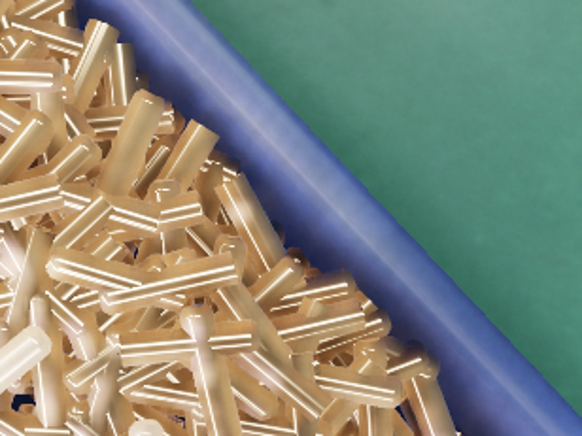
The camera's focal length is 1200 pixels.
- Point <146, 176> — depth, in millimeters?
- 206 mm
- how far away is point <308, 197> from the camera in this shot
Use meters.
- 0.207 m
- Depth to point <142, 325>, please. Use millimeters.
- 199 mm
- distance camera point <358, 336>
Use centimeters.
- 21.0 cm
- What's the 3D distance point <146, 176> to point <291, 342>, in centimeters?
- 3.8 cm
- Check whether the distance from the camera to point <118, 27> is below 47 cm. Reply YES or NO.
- YES
